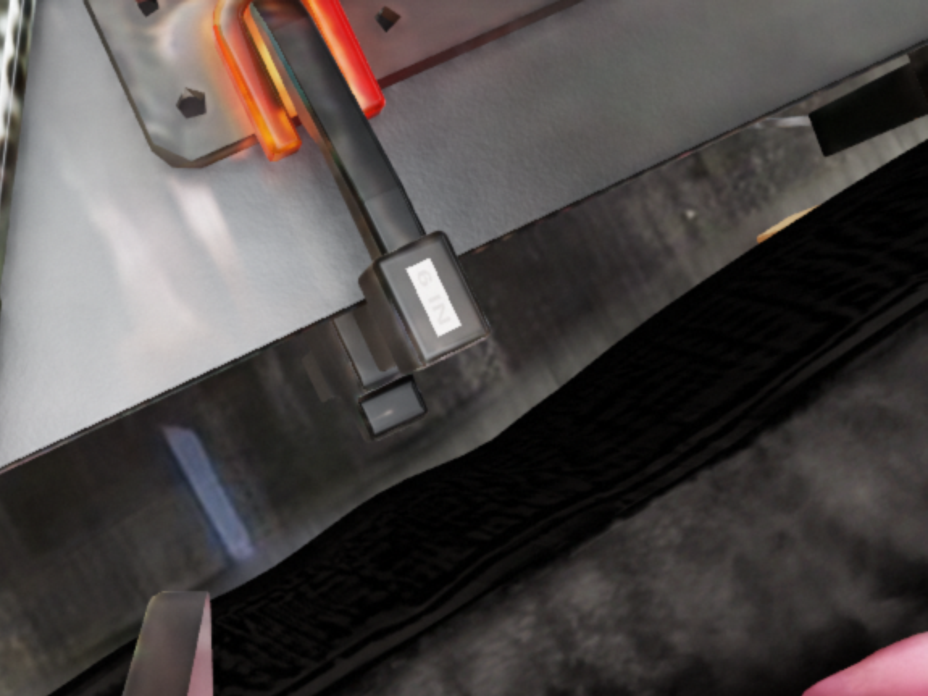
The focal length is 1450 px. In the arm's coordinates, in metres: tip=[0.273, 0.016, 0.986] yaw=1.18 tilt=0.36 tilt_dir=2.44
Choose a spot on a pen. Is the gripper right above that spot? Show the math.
Pen: at (8, 91)
Where the gripper would land: (215, 485)
Error right in the picture ≈ -0.084 m
Error up in the picture ≈ 0.105 m
Picture right, in the arm's axes = (cos(yaw), sin(yaw)) = (cos(1.18), sin(1.18)) = (0.381, 0.925)
Picture up, in the arm's axes = (-sin(yaw), cos(yaw)) = (-0.925, 0.381)
Move = error right * picture right + error up * picture up = -0.084 * (0.381, 0.925) + 0.105 * (-0.925, 0.381) = (-0.129, -0.038) m
Goal = tip + move = (0.273, 0.016) + (-0.129, -0.038) = (0.144, -0.022) m
Length of the move = sqrt((-0.129)^2 + (-0.038)^2) = 0.134 m
Lined up (within 0.02 m)? 0.134 >= 0.02, so no
